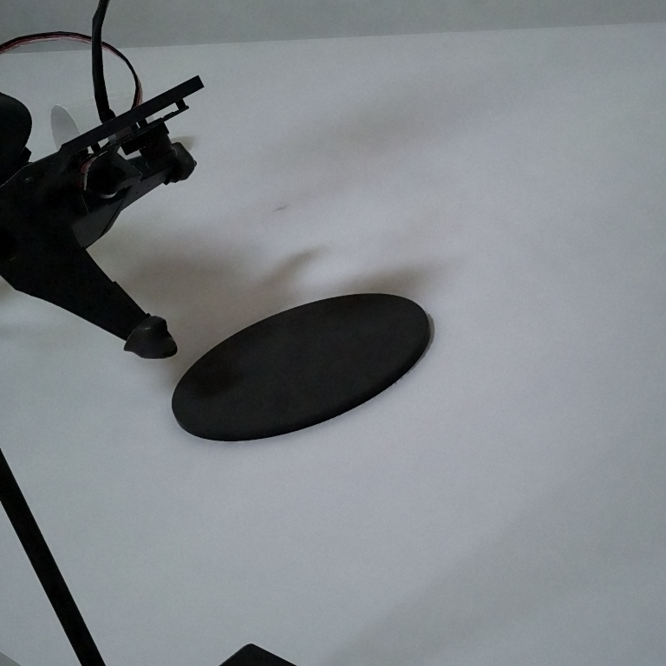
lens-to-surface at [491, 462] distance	53.5 centimeters
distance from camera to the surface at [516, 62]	98.6 centimeters
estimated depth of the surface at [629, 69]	89.2 centimeters
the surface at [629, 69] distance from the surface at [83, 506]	46.1 centimeters
